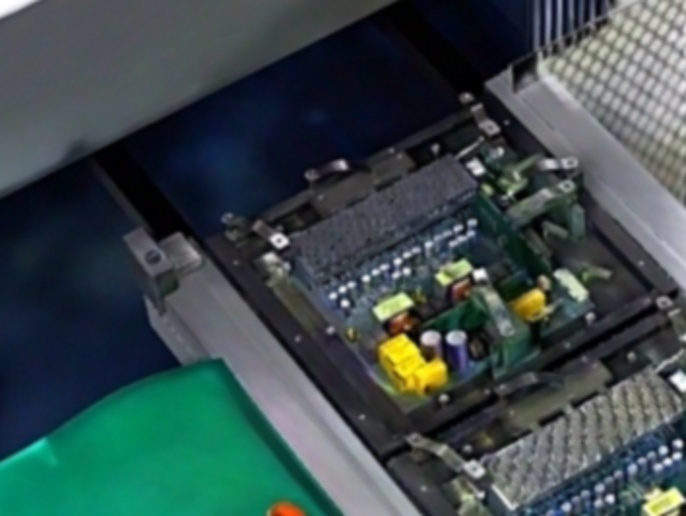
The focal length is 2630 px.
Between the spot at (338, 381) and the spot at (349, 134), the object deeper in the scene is the spot at (349, 134).
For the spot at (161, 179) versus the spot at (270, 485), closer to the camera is the spot at (270, 485).
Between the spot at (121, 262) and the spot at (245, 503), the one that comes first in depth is the spot at (245, 503).
